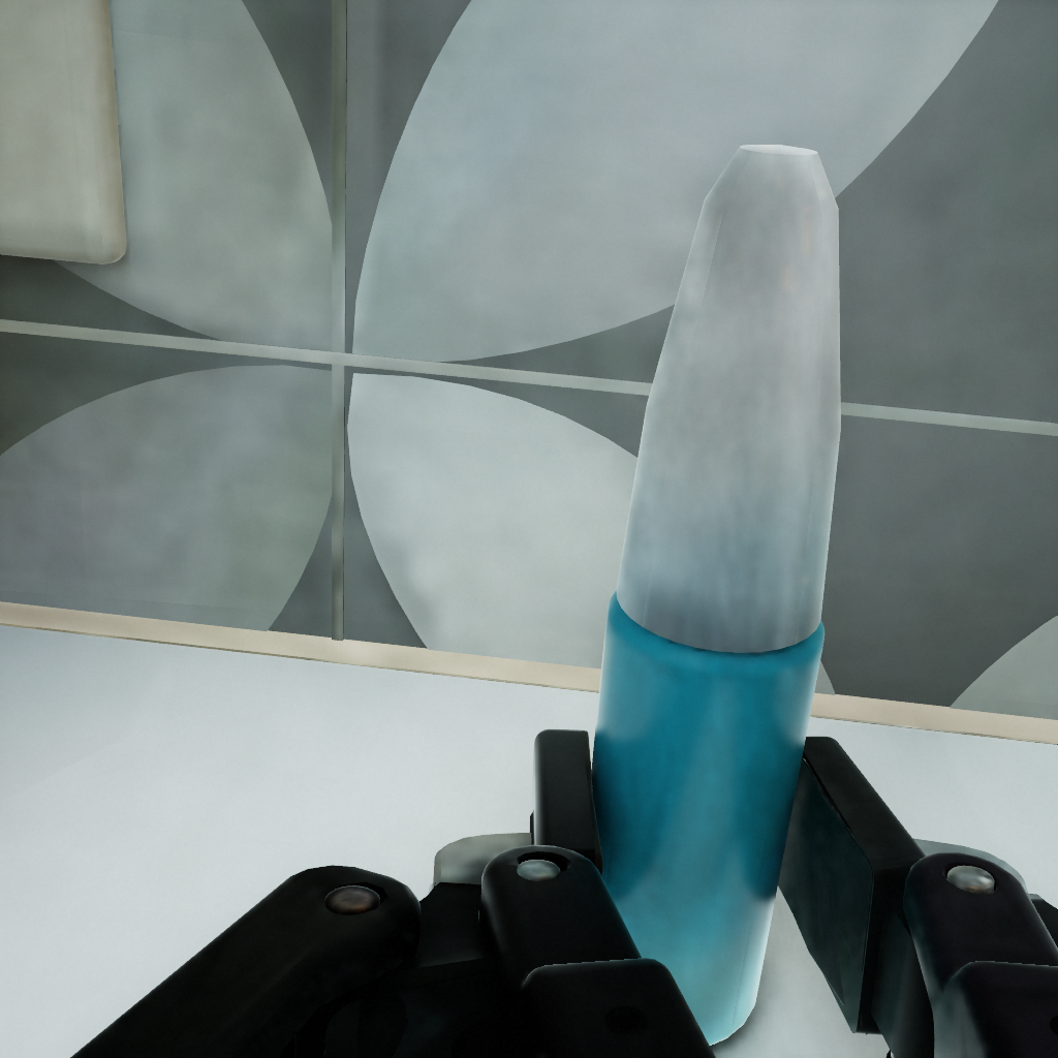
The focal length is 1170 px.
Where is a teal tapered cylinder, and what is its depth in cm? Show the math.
Position in the image: (679, 625)
Edge pixels: (619, 570), (822, 609)
Size in the image = √((822 − 619)² + (609 − 570)²) = 207 px
Real size ≈ 2.4 cm
Distance from the camera = focal length × real size / size in the image = 1170 × 2.4 / 207 = 13.6 cm
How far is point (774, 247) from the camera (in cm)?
11.8
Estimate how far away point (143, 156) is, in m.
0.21
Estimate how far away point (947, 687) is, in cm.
23.7
